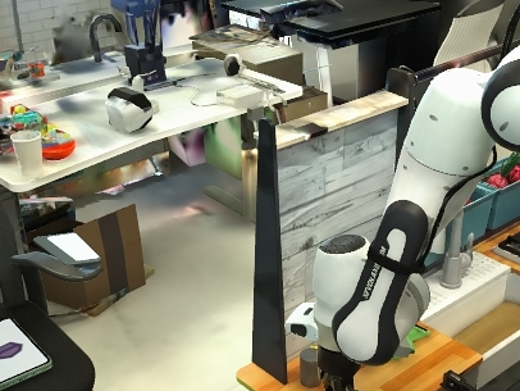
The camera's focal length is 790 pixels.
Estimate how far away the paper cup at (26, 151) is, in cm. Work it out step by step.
Actual size ≈ 13.5 cm
Opposite edges: (25, 131), (29, 179)
Apparent size = √((29 − 25)² + (179 − 131)²) = 48 px
Distance = focal length × actual size / apparent size = 790 × 13.5 / 48 = 222.2 cm
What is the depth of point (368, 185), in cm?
149.4
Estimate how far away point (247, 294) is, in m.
2.775
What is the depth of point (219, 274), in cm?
288.7
